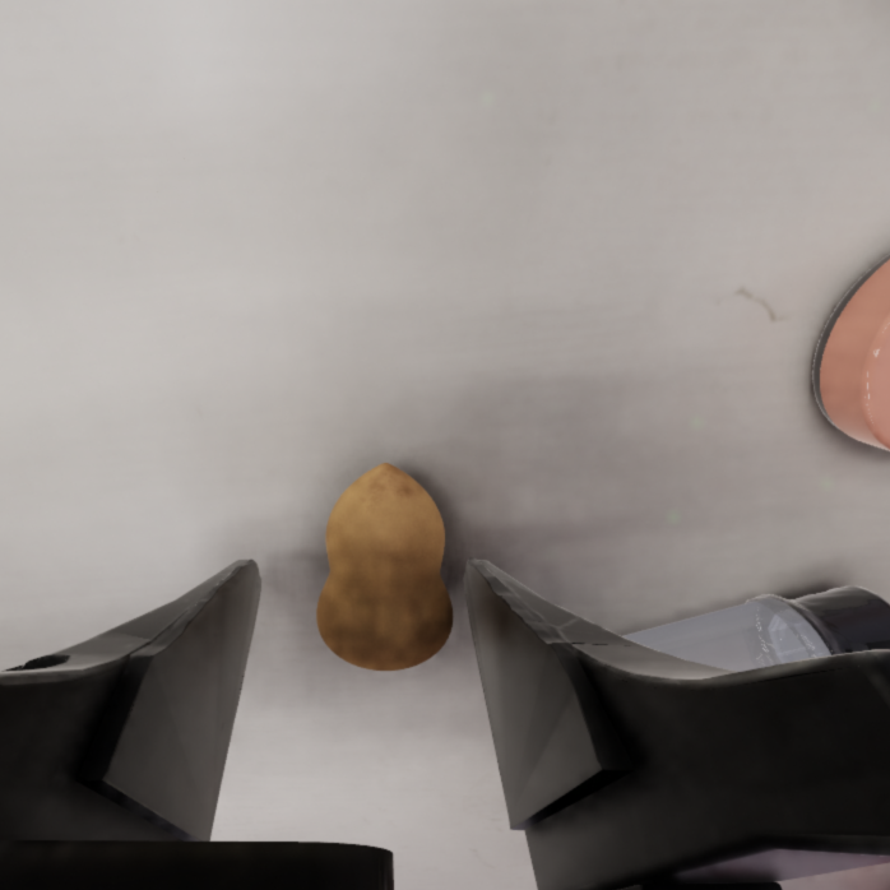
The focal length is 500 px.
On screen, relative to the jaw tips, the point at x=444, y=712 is lower.
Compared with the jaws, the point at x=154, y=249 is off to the left.
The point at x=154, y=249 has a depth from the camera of 13 cm.
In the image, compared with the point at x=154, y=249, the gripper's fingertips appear lower.
